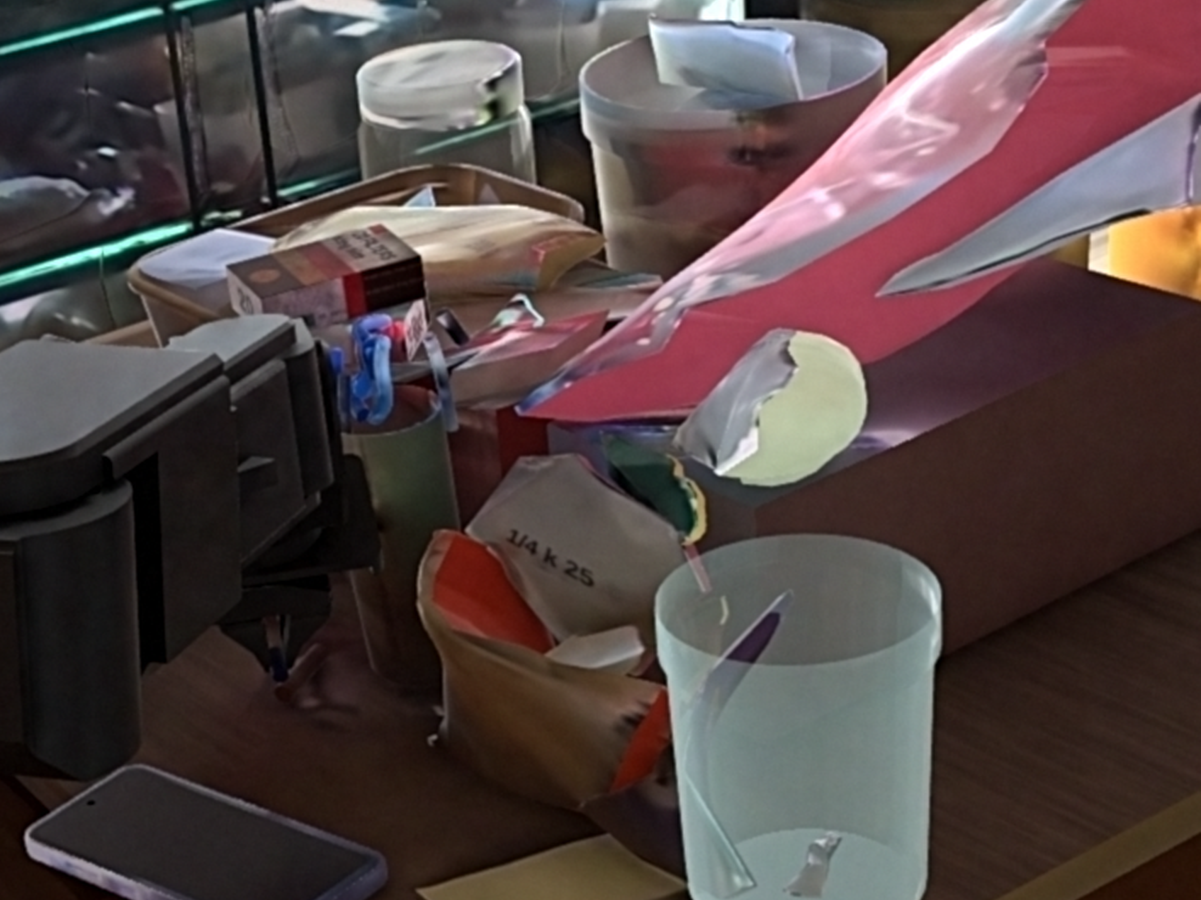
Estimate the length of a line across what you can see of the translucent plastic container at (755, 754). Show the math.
True span ~ 10.4 cm
Opposite edges: (674, 741), (930, 741)
Apparent span = 930 - 674 = 256 px
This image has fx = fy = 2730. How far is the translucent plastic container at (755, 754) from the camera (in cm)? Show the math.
Depth = focal length * true span / apparent span = 2730 * 10.4 / 256 = 110.9 cm
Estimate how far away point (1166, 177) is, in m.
1.142
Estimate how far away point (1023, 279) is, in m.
1.433
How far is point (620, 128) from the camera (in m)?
1.471
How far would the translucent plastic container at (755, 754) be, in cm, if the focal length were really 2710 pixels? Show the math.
Depth = focal length * true span / apparent span = 2710 * 10.4 / 256 = 110.1 cm
